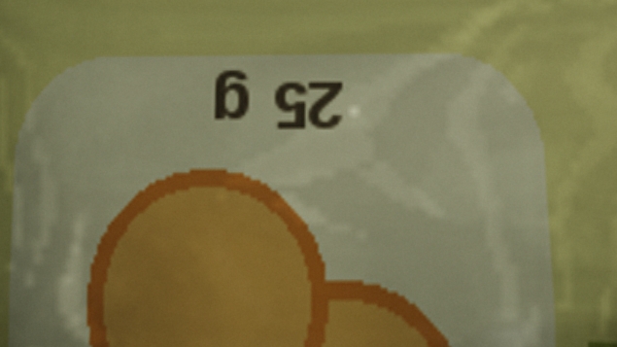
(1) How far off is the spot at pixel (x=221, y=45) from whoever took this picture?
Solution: about 74 millimetres
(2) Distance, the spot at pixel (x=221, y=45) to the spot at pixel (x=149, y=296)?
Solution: about 19 millimetres
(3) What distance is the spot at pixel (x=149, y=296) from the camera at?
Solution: about 67 millimetres
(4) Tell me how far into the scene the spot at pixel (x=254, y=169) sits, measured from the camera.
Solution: about 70 millimetres
